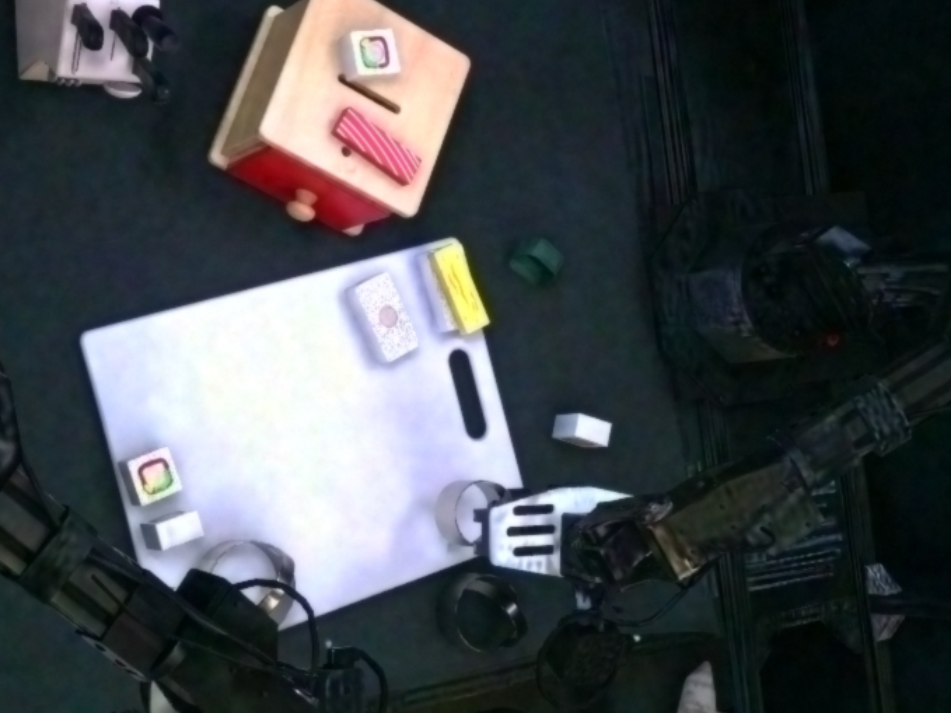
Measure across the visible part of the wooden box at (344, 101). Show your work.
Physical span ≈ 18.5 cm
Edges: (297, 219), (383, 5)
Span in pixels = √((383 - 297)² + (219 - 5)²) = 231 px
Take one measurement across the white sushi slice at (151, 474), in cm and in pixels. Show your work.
Physical span ≈ 4.1 cm
Edges: (125, 485), (174, 466)
Span in pixels = √((174 - 125)² + (485 - 466)²) = 53 px
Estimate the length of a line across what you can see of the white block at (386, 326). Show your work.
Physical span ≈ 7.2 cm
Edges: (364, 278), (400, 357)
Span in pixels = √((400 - 364)² + (357 - 278)²) = 87 px
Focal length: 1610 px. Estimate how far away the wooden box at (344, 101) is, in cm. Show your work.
Distance from the camera = focal length · physical span / span in pixels = 1610 · 18.5 / 231 = 128.9 cm
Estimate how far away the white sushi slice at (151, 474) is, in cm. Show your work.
Distance from the camera = focal length · physical span / span in pixels = 1610 · 4.1 / 53 = 124.5 cm
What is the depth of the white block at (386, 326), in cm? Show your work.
Distance from the camera = focal length · physical span / span in pixels = 1610 · 7.2 / 87 = 133.2 cm
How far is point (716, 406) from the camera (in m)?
1.521
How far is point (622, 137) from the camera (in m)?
1.529
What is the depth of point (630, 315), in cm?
151.0
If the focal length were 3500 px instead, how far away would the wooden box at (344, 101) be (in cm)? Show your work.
Distance from the camera = focal length · physical span / span in pixels = 3500 · 18.5 / 231 = 280.3 cm
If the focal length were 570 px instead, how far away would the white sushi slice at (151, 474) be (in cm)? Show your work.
Distance from the camera = focal length · physical span / span in pixels = 570 · 4.1 / 53 = 44.1 cm
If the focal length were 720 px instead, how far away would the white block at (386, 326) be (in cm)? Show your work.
Distance from the camera = focal length · physical span / span in pixels = 720 · 7.2 / 87 = 59.6 cm
